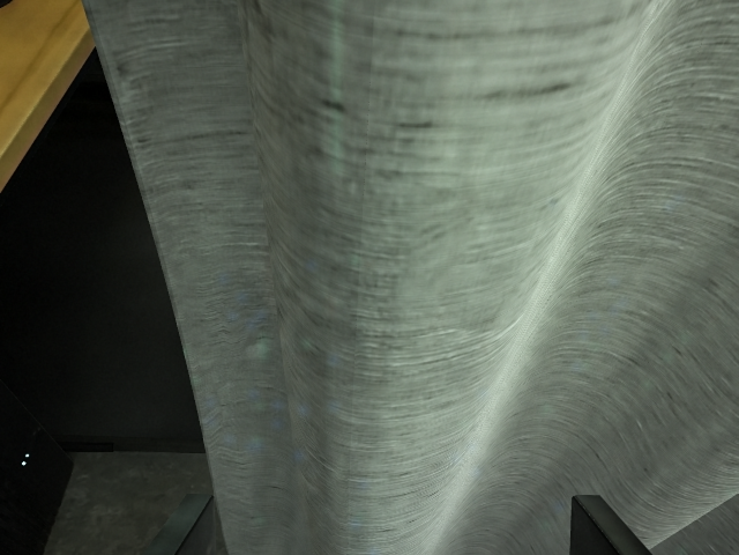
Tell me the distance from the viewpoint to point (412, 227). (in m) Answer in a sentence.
Relative to the camera, point (412, 227) sits at a depth of 0.113m.
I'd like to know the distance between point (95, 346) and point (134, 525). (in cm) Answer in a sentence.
Between point (95, 346) and point (134, 525), the distance is 54.5cm.
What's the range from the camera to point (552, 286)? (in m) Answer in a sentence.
The distance between the lens and point (552, 286) is 0.240m.
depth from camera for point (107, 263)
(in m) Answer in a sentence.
The camera sees point (107, 263) at a depth of 1.853m.
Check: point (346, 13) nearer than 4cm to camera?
nope
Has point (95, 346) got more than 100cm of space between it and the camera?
yep
